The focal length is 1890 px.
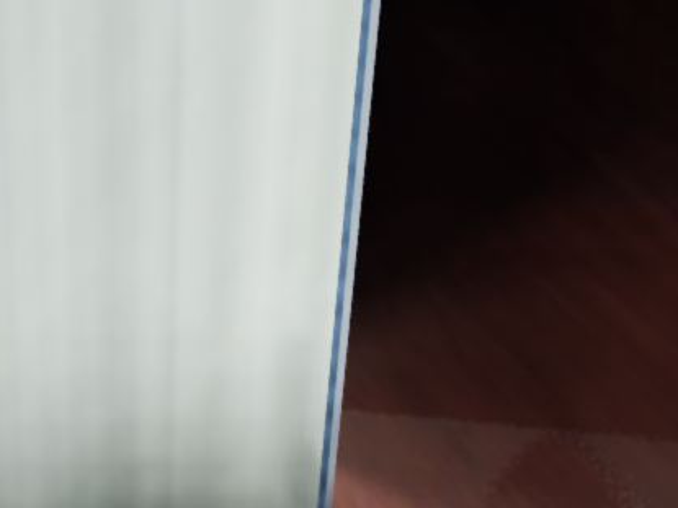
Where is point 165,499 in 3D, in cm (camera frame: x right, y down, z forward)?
(-0.5, 0.8, 5.8)

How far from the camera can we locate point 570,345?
0.21 m

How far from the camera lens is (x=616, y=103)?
192 mm

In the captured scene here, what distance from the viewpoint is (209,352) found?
0.06 meters

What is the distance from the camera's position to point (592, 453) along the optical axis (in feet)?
0.70

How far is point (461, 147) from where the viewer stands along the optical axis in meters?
0.21

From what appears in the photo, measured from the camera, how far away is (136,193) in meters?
0.05

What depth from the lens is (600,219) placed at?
0.20 meters

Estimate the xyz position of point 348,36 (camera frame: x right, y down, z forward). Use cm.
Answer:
(0.0, -0.6, 4.9)

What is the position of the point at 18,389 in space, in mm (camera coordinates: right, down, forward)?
(-9, 4, 55)

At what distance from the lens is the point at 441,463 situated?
0.23m

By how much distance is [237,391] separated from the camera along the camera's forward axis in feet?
0.18
